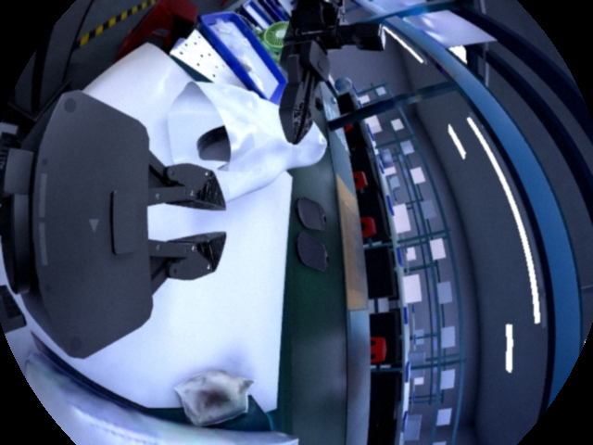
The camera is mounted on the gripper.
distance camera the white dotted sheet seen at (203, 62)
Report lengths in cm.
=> Depth: 35.4cm.
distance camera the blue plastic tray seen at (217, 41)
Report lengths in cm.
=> Depth: 35.5cm.
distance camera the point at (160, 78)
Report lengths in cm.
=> Depth: 25.7cm.
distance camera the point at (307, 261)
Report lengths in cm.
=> Depth: 54.6cm.
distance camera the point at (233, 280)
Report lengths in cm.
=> Depth: 32.6cm.
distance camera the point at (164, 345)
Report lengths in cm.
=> Depth: 19.8cm.
